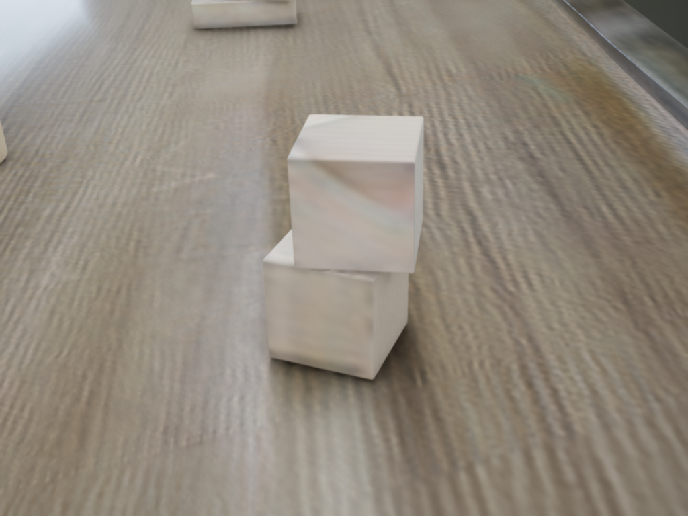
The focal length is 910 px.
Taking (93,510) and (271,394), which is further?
(271,394)

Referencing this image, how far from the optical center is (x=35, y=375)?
0.242m

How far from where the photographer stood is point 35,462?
21.3 cm

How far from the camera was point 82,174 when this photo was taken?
0.355 metres

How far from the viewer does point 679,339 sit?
24.8 centimetres

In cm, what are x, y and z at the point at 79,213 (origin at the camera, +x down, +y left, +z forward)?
(-1.6, 9.4, 32.5)

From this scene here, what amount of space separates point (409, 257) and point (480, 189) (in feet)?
0.398

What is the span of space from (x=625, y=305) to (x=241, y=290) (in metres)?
0.113

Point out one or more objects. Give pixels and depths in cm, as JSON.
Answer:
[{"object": "plain wooden block", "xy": [326, 308], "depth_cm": 22.9}, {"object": "plain wooden cube", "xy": [382, 177], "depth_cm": 20.9}]

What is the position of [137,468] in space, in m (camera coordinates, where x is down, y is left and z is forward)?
(0.049, 0.048, 0.210)

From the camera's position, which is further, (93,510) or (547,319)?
(547,319)

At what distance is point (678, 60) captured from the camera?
0.428 m

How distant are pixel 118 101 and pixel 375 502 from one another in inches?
11.13

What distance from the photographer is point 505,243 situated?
297 mm

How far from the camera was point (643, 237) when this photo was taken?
298 mm

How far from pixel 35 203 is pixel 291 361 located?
0.469 feet

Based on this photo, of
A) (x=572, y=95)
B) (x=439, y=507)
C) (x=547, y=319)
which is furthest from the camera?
(x=572, y=95)

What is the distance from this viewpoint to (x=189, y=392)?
0.234m
